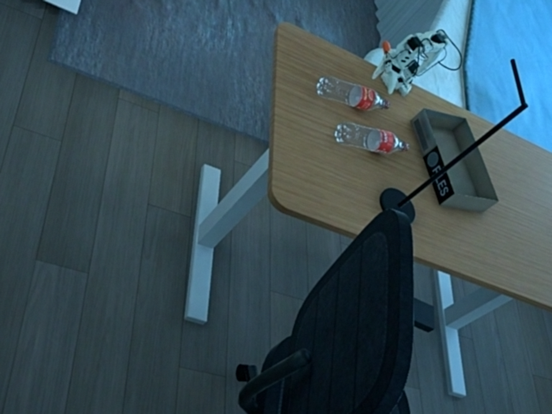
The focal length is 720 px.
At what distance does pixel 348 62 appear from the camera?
7.357ft

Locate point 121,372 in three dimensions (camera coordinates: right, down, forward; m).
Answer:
(-0.457, 0.491, 2.133)

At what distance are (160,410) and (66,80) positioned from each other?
1.222 metres

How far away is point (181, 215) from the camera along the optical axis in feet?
8.366

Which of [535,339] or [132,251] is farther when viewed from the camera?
[535,339]

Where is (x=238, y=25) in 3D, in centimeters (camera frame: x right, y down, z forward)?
(-16.9, -82.6, 327.4)

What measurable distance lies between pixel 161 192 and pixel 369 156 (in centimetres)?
84.5

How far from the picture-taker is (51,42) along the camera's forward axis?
8.675ft

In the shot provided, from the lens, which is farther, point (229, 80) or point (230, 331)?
point (229, 80)

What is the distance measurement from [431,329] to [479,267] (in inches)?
10.84

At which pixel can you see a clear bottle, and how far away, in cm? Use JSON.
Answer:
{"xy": [359, 100], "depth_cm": 208.9}

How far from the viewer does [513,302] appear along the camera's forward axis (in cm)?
329.5

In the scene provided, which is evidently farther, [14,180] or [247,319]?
[247,319]

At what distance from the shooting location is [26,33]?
2.605m

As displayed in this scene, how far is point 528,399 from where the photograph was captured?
3008 mm

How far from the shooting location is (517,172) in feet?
7.994

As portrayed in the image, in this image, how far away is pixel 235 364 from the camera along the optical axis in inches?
92.55

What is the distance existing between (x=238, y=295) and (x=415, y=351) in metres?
0.781
